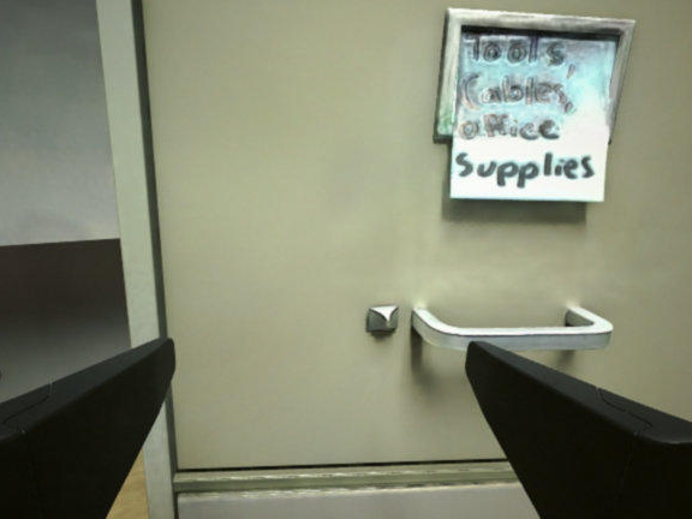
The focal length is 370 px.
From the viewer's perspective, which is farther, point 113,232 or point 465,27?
point 113,232

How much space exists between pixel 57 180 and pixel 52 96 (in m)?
0.151

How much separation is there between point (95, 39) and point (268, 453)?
804 mm

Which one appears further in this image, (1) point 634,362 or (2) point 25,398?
(1) point 634,362

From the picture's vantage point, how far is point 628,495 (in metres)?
0.065

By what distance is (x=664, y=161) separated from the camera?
0.199m

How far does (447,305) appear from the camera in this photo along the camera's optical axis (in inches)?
7.86

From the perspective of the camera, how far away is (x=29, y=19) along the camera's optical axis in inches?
23.15

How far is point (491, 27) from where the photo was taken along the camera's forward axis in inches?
6.62

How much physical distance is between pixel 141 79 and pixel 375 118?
0.344 ft

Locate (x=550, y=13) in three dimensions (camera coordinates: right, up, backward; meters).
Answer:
(0.091, 0.110, -0.173)

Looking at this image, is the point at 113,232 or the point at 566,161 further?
the point at 113,232

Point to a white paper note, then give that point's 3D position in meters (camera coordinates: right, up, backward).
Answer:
(507,139), at (0.074, 0.056, -0.179)

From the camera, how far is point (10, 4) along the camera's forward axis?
0.570m

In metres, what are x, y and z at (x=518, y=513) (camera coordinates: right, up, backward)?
(0.104, -0.156, -0.234)

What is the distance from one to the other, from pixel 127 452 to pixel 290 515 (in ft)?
0.550

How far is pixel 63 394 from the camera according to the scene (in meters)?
0.065

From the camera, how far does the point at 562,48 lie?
0.580 ft
